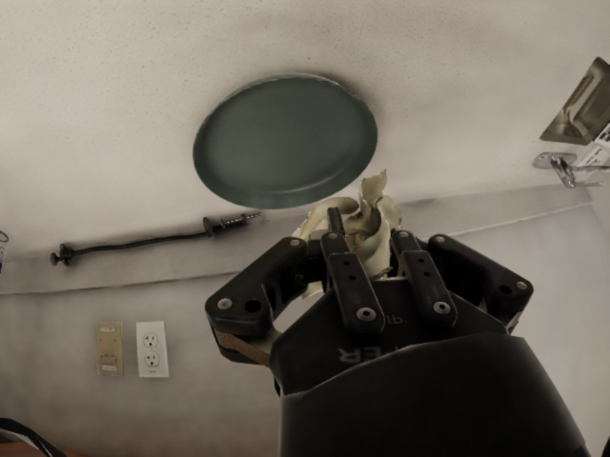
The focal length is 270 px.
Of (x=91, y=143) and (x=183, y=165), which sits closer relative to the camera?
(x=91, y=143)

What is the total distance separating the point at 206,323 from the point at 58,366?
16.42 inches

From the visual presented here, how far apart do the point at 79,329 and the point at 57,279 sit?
0.150m

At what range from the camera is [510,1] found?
17.8 cm

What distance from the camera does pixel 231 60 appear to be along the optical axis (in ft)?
0.797

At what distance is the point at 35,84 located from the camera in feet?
0.559

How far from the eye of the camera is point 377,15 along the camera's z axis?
216 millimetres

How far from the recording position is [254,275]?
10.2 centimetres

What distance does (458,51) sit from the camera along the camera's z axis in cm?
25.8

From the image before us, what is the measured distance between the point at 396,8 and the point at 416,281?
0.926 ft

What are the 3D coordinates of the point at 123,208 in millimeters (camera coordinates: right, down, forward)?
(-334, -36, 423)

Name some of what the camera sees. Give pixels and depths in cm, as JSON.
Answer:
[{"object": "black clamp mount", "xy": [241, 223], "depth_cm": 53.3}, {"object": "note", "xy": [588, 158], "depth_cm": 53.5}, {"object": "dark green plate", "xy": [292, 141], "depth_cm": 36.3}]

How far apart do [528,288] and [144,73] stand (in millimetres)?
358

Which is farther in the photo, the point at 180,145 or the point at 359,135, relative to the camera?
the point at 359,135

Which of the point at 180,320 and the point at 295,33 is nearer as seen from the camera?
the point at 295,33

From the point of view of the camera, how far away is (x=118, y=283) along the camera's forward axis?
1.576ft

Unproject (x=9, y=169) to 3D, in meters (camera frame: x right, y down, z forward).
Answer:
(-0.483, -0.096, 0.245)

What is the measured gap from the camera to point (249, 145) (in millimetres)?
353
